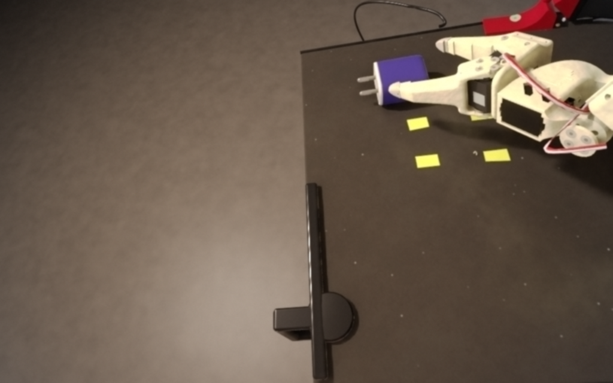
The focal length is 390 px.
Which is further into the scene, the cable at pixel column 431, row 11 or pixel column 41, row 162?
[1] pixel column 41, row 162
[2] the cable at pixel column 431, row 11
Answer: 1
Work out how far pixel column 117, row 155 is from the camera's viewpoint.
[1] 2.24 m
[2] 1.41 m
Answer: 2
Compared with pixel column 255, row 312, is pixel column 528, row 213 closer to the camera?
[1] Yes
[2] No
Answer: 1
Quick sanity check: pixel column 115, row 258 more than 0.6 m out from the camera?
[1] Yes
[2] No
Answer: 1
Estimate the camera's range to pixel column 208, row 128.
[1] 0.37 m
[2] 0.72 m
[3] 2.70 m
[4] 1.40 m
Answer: 4
